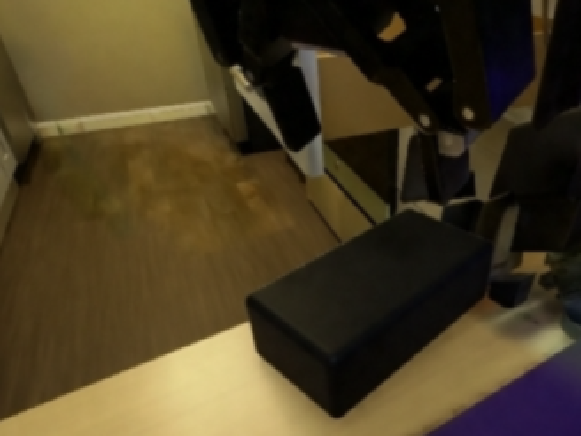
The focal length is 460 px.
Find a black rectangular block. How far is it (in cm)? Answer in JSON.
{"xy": [356, 293], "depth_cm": 25.4}
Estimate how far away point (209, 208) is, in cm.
195.7
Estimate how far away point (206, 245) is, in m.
1.73
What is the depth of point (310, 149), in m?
0.55
